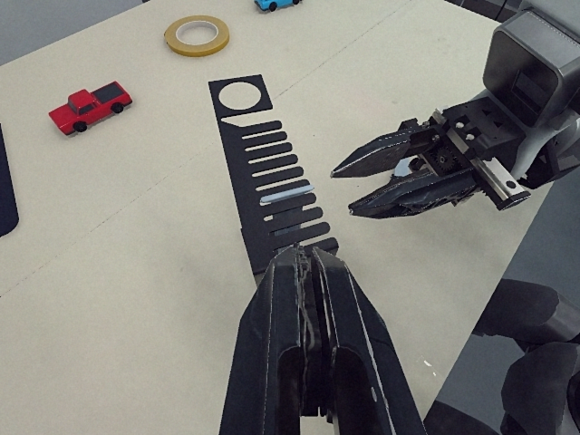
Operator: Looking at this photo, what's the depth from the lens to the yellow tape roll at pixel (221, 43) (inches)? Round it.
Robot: It's 19 inches away.
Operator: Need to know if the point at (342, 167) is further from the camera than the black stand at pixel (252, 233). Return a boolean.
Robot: True
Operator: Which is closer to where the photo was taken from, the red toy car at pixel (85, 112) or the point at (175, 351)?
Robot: That would be the point at (175, 351).
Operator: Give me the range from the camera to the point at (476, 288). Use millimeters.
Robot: The point at (476, 288) sits about 308 millimeters away.
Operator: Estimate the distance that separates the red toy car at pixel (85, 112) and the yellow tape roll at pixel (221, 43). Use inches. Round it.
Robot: I get 10 inches.
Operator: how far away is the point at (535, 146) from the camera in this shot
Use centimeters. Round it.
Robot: I'd say 15 centimeters.
